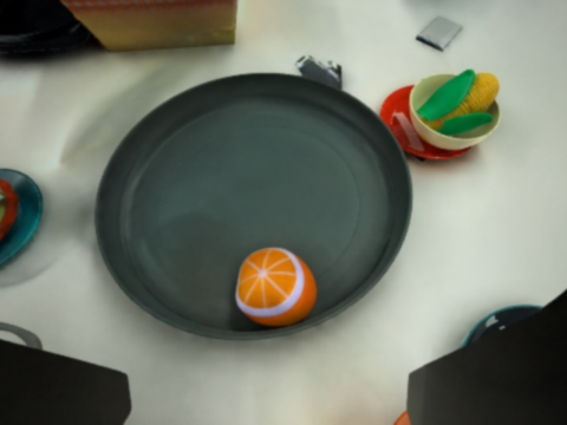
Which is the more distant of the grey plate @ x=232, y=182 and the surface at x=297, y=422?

Of the grey plate @ x=232, y=182 and the surface at x=297, y=422, the more distant from the viewpoint is the grey plate @ x=232, y=182.

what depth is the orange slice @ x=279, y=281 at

Along the camera's viewing axis, the orange slice @ x=279, y=281 is 0.264 m out.

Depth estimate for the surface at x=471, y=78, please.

The estimated depth of the surface at x=471, y=78 from the camera is 0.328 m.

